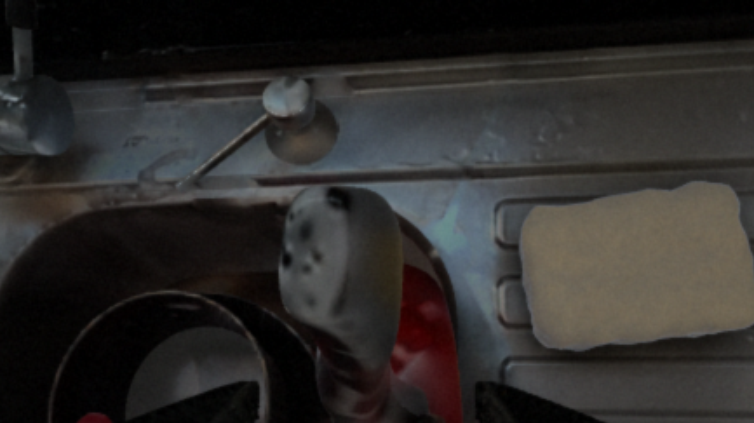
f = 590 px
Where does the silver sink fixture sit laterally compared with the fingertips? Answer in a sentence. Relative to the jaws, the side-to-side position of the silver sink fixture is 4.5cm left.
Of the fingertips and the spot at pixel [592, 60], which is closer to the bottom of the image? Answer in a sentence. The fingertips are closer to the bottom edge than the spot at pixel [592, 60].
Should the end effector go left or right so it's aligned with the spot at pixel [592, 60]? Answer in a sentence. To grasp the spot at pixel [592, 60], the jaws have to slide right.
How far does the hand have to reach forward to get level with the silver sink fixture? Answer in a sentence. The gripper's remaining advance to be level with the silver sink fixture is 18.0cm.
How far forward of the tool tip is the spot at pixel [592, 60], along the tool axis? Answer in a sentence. Looking down the gripper's axis, the fingertips are behind the spot at pixel [592, 60] by 20.4cm.
